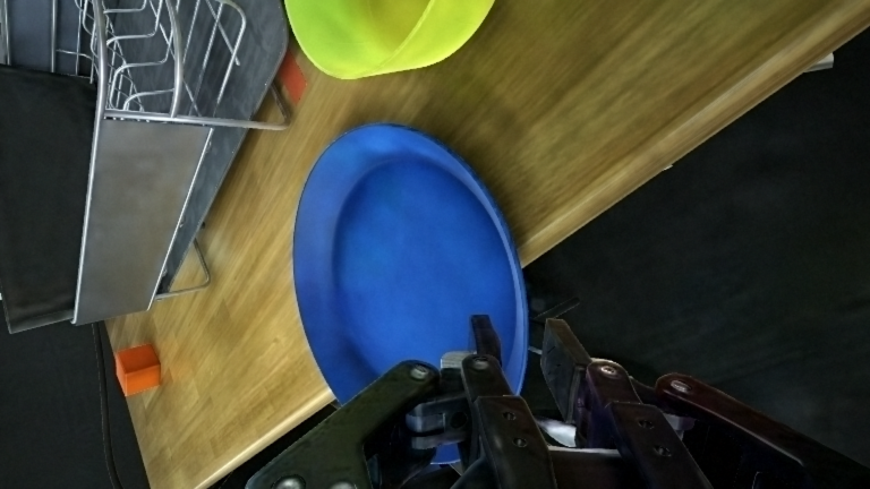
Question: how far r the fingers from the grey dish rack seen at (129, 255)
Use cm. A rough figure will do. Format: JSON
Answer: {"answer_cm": 32}

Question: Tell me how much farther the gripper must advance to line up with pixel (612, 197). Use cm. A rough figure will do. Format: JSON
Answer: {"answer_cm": 2}

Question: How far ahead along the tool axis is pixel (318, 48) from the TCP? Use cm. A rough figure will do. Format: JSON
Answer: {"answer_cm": 7}

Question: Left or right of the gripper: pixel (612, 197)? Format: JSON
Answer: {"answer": "right"}

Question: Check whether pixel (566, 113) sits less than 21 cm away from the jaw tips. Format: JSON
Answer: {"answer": true}

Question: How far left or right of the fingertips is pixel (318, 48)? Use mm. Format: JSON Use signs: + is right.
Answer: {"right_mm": -91}

